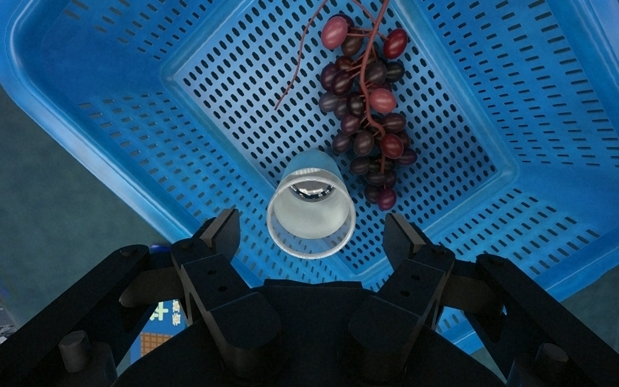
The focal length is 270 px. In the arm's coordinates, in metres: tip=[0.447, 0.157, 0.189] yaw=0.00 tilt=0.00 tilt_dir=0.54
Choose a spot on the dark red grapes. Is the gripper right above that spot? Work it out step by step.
Dark red grapes: pixel (333, 30)
Going straight down, the gripper lands at: (311, 175)
Offset right in the image ≈ 0.012 m
Offset up in the image ≈ 0.110 m
Image right, in the arm's axes = (cos(yaw), sin(yaw)) = (cos(0.00), sin(0.00)) = (1.000, 0.000)
Image up, in the arm's axes = (-sin(yaw), cos(yaw)) = (0.000, 1.000)
Move = offset right · image right + offset up · image up = 0.012 · (1.000, 0.000) + 0.110 · (0.000, 1.000) = (0.012, 0.110) m
Goal = tip + move = (0.447, 0.157) + (0.012, 0.110) = (0.459, 0.267) m
Distance to move = √(0.012² + 0.110²) = 0.111 m
Lined up (within 0.02 m)? 0.111 ≥ 0.02, so no
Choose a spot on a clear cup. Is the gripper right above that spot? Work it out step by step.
Clear cup: pixel (306, 225)
Going straight down, the gripper lands at: (311, 175)
Offset right in the image ≈ -0.002 m
Offset up in the image ≈ -0.025 m
Image right, in the arm's axes = (cos(yaw), sin(yaw)) = (cos(0.00), sin(0.00)) = (1.000, 0.000)
Image up, in the arm's axes = (-sin(yaw), cos(yaw)) = (0.000, 1.000)
Move = offset right · image right + offset up · image up = -0.002 · (1.000, 0.000) + (-0.025) · (0.000, 1.000) = (-0.002, -0.025) m
Goal = tip + move = (0.447, 0.157) + (-0.002, -0.025) = (0.445, 0.132) m
Distance to move = √((-0.002)² + (-0.025)²) = 0.025 m
Lined up (within 0.02 m)? 0.025 ≥ 0.02, so no
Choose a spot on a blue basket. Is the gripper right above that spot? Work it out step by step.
Blue basket: pixel (61, 68)
Going straight down, the gripper lands at: (311, 175)
Offset right in the image ≈ -0.148 m
Offset up in the image ≈ 0.079 m
Image right, in the arm's axes = (cos(yaw), sin(yaw)) = (cos(0.00), sin(0.00)) = (1.000, 0.000)
Image up, in the arm's axes = (-sin(yaw), cos(yaw)) = (0.000, 1.000)
Move = offset right · image right + offset up · image up = -0.148 · (1.000, 0.000) + 0.079 · (0.000, 1.000) = (-0.148, 0.079) m
Goal = tip + move = (0.447, 0.157) + (-0.148, 0.079) = (0.299, 0.236) m
Distance to move = √((-0.148)² + 0.079²) = 0.168 m
Lined up (within 0.02 m)? 0.168 ≥ 0.02, so no
